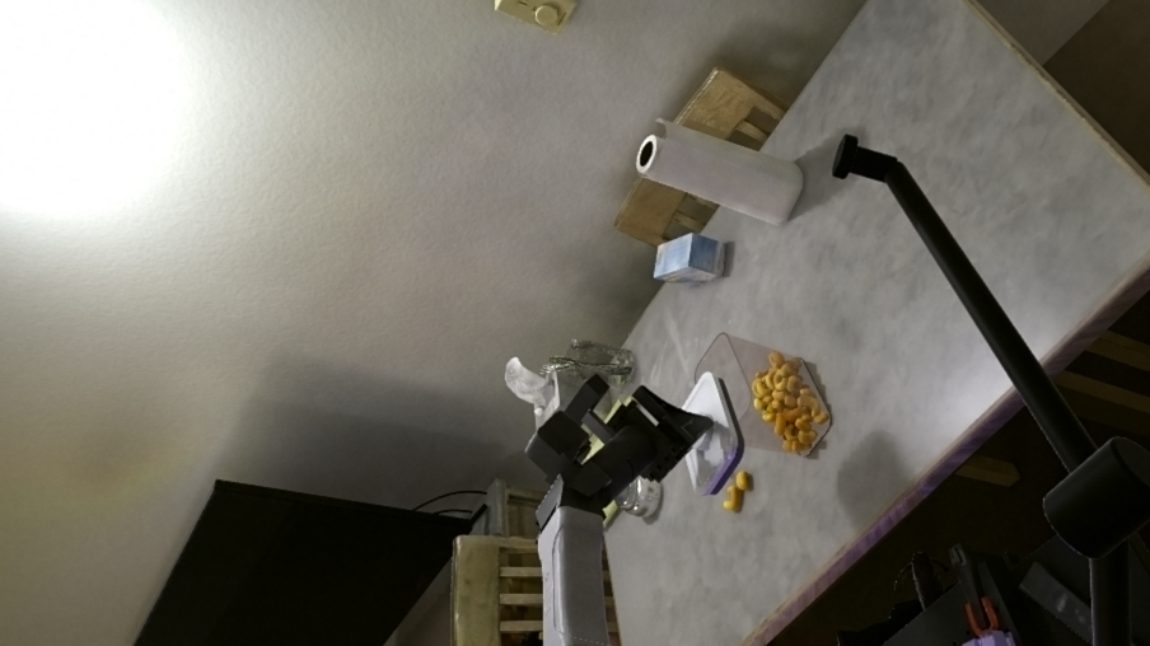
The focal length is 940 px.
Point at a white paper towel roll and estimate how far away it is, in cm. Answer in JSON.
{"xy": [692, 150], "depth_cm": 152.0}
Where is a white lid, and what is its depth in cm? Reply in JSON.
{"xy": [710, 474], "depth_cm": 121.6}
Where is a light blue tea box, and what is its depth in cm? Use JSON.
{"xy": [692, 251], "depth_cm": 173.6}
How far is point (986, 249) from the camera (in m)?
1.215
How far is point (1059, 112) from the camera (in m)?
1.178
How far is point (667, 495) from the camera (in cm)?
170.4
